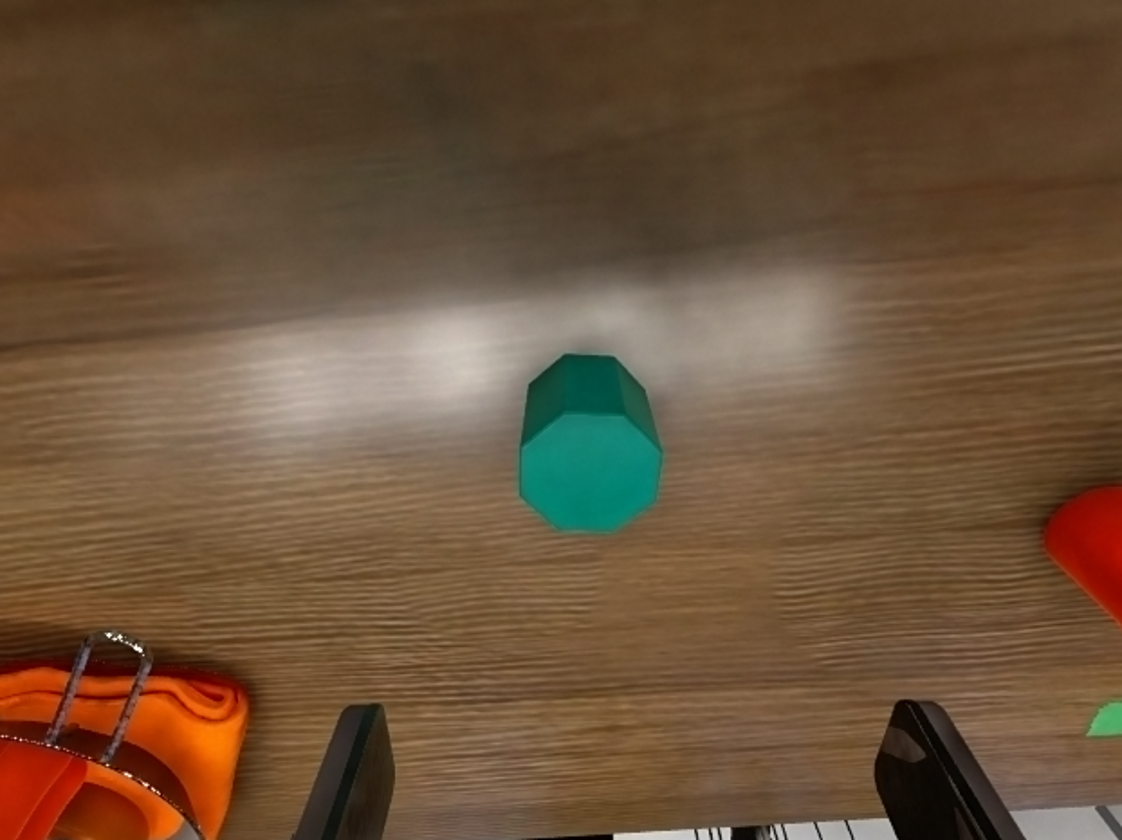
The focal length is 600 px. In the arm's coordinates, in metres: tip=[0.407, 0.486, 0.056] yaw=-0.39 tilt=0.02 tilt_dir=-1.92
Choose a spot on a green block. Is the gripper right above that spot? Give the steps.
Green block: at (614, 460)
Going straight down, the gripper lands at: (610, 513)
Gap right in the image ≈ 0.000 m
Gap up in the image ≈ 0.017 m
Image right, in the arm's axes = (cos(yaw), sin(yaw)) = (cos(-0.39), sin(-0.39)) = (0.925, -0.380)
Image up, in the arm's axes = (-sin(yaw), cos(yaw)) = (0.380, 0.925)
Move = gap right × image right + gap up × image up = 0.000 × (0.925, -0.380) + 0.017 × (0.380, 0.925) = (0.006, 0.016) m
Goal = tip + move = (0.407, 0.486) + (0.006, 0.016) = (0.413, 0.502) m
Length of the move = √(0.006² + 0.016²) = 0.017 m
Lined up (within 0.02 m)? 0.017 < 0.02, so yes
